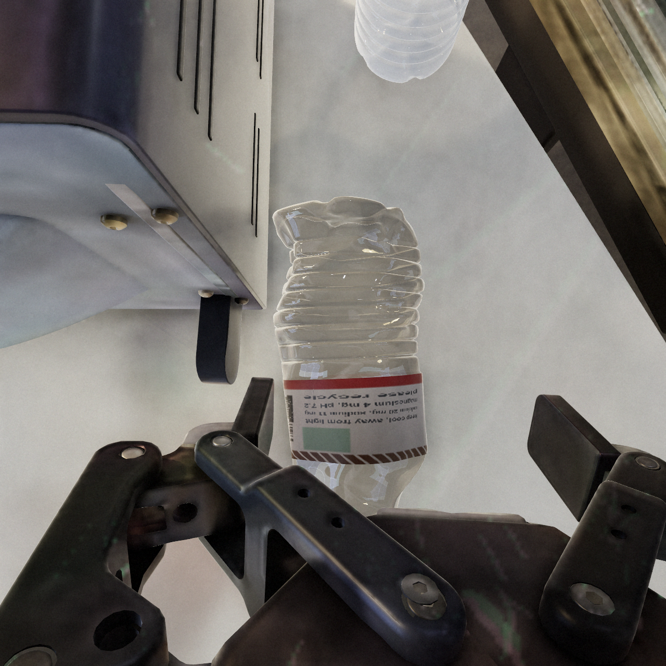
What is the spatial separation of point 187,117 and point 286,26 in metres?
0.238

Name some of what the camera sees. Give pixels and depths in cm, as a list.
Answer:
- empty clear bottle (332, 341): 22.5 cm

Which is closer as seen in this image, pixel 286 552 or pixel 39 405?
pixel 286 552

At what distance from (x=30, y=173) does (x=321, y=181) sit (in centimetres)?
21.0

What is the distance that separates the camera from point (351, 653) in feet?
0.210

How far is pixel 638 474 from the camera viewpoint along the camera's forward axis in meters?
0.107

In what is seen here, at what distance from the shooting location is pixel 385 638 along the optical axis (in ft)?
0.215

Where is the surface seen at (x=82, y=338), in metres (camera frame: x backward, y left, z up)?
(-0.282, 0.149, -0.003)

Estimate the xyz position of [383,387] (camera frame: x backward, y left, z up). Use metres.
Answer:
(-0.220, -0.023, -0.025)

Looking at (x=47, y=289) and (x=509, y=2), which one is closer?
(x=47, y=289)

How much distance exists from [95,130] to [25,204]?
50 mm

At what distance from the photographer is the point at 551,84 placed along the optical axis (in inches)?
16.31

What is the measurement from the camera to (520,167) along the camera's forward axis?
0.294 meters

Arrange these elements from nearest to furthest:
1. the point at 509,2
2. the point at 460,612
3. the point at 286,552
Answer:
the point at 460,612
the point at 286,552
the point at 509,2

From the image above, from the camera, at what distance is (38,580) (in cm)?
7.0

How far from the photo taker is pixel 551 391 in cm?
27.7

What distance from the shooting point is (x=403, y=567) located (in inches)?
2.83

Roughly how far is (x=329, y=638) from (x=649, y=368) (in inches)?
11.16
